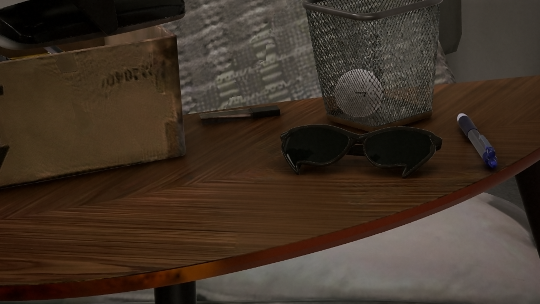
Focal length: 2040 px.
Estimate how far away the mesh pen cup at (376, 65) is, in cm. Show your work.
Actual size ≈ 10.5 cm
Endpoints: (316, 65), (436, 65)
Apparent size = 436 − 316 = 120 px
Depth = focal length × actual size ÷ apparent size = 2040 × 10.5 ÷ 120 = 178.5 cm
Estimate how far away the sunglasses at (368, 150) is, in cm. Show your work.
Actual size ≈ 13.1 cm
Endpoints: (281, 147), (434, 153)
Apparent size = √((434 − 281)² + (153 − 147)²) = 153 px
Depth = focal length × actual size ÷ apparent size = 2040 × 13.1 ÷ 153 = 174.7 cm
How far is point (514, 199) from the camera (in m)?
2.935
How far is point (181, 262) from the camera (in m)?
1.491
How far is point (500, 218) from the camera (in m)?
2.349
